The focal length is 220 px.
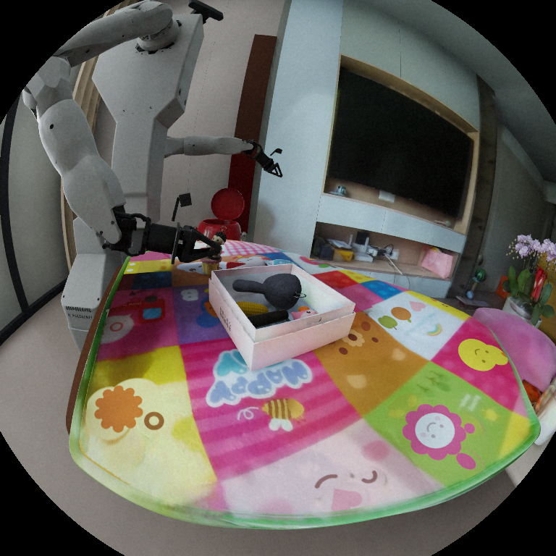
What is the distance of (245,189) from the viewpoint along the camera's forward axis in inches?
54.57

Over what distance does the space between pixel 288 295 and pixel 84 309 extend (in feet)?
2.40

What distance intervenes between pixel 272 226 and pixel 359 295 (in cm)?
110.0

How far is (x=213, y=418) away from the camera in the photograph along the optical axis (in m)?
0.21

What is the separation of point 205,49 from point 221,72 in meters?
0.28

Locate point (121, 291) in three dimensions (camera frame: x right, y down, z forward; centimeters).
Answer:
(-34.5, 3.0, 39.8)

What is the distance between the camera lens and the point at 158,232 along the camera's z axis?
0.37 metres

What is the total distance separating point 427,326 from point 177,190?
5.170ft

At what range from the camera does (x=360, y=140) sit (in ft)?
4.46

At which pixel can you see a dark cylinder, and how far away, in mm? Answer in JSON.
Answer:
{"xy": [271, 316], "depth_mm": 336}

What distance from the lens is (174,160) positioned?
49.22 inches

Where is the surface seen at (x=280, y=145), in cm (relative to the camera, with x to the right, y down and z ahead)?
(1.7, -90.1, 129.6)

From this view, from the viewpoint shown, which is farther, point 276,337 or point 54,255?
point 54,255

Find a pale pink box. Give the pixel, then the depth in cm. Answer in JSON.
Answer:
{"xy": [276, 349], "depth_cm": 28.6}

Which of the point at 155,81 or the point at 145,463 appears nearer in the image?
the point at 145,463

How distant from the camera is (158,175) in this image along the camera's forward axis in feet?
2.23

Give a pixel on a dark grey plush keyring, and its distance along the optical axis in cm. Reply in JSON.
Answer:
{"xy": [277, 293], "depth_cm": 39.0}

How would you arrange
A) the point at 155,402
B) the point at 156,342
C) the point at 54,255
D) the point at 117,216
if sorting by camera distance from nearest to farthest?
the point at 155,402, the point at 156,342, the point at 117,216, the point at 54,255

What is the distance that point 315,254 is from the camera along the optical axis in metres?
1.78

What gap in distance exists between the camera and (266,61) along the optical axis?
1.00 metres
